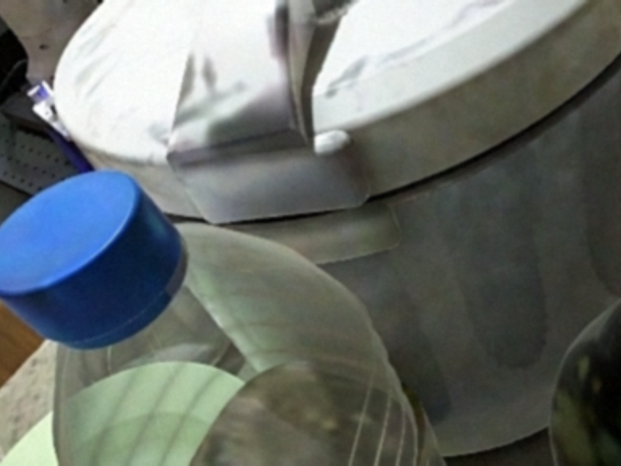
* **the spot at pixel x=369, y=128 depth estimate (cm):** 19.4
* **the spot at pixel x=510, y=76 range from camera (cm):** 19.3
* **proximity winner the spot at pixel x=405, y=319 vs the spot at pixel x=367, y=20:** spot at pixel x=367, y=20
* **proximity winner the spot at pixel x=422, y=23 vs the spot at pixel x=375, y=285:** spot at pixel x=422, y=23
* **viewer distance to the spot at pixel x=130, y=114 (cm):** 23.7
